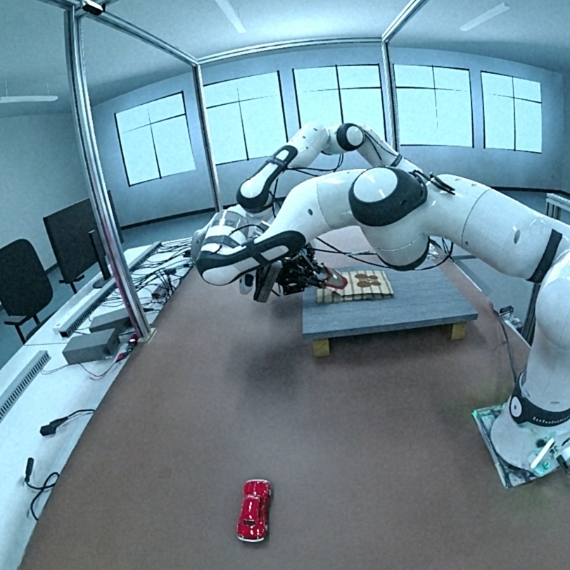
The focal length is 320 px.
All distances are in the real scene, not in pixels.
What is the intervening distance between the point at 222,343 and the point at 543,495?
0.896 m

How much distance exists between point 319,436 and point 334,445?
38 millimetres

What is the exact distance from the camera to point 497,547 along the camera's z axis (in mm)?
301

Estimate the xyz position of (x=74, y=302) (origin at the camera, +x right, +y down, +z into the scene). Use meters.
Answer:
(-1.123, 0.074, 1.479)

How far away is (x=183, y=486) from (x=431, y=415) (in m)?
0.522

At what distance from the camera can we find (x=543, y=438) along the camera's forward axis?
363 millimetres

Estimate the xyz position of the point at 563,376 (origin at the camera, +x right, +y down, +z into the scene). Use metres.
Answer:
(0.387, 0.121, 0.320)

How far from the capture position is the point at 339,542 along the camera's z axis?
1.264ft

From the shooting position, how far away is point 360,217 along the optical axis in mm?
464

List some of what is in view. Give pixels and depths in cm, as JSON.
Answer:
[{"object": "red toy car", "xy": [254, 515], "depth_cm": 41.7}]

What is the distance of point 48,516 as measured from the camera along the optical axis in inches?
16.89

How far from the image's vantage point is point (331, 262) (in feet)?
4.550

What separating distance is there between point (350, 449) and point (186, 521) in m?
0.337

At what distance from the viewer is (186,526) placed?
1.438 ft

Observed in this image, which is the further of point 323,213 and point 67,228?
point 67,228

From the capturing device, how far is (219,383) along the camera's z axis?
2.573ft

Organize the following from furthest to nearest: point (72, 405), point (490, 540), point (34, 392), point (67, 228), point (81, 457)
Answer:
point (67, 228) > point (34, 392) > point (72, 405) > point (81, 457) > point (490, 540)

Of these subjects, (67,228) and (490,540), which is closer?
(490,540)
